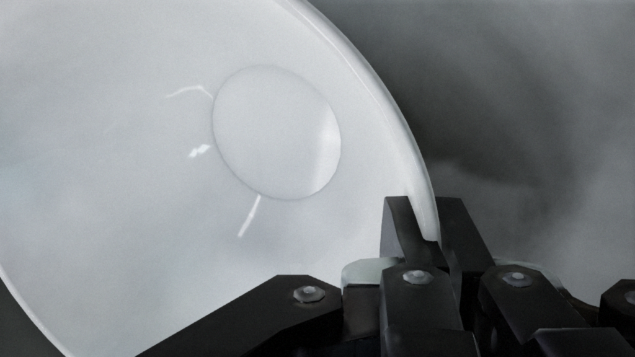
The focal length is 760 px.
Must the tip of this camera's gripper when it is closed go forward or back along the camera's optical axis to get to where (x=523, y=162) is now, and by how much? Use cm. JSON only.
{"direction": "forward", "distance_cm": 2.2}

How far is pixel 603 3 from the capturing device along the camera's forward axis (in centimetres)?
16.6

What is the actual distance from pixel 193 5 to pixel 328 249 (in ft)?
0.25

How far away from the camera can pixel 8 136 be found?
19.6cm

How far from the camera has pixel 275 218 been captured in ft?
0.74

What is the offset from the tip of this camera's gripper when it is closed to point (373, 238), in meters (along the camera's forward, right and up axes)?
(0.026, -0.008, -0.002)

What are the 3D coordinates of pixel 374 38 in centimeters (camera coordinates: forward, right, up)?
(19.5, 1.5, 3.6)

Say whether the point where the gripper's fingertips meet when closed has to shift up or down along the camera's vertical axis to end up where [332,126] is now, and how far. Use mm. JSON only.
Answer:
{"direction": "up", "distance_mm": 27}

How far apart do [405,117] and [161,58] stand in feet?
0.22

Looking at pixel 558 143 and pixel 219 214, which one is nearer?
pixel 558 143

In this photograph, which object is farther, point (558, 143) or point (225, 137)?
point (225, 137)

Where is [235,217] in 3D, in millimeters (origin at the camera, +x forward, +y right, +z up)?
(227, -25, -12)

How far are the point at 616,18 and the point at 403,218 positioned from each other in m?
0.07

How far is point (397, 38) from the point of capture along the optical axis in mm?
192

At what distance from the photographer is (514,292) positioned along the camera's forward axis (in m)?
0.12

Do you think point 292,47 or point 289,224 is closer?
point 292,47

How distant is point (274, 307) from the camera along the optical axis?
0.373ft

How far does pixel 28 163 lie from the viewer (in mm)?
203

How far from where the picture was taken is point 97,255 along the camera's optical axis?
0.22 metres

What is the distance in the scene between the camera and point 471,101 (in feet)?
0.63

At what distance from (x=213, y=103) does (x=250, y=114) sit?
1.2 cm

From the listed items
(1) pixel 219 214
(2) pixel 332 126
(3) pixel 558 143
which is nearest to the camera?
(3) pixel 558 143

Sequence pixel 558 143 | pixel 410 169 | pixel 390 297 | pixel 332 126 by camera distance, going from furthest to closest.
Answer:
pixel 332 126 → pixel 558 143 → pixel 410 169 → pixel 390 297

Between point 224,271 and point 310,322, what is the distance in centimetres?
11.5

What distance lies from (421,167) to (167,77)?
9.8 centimetres

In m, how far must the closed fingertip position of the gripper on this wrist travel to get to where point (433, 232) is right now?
0.03

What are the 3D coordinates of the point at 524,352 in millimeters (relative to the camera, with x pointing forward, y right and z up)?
(106, 29, -24)
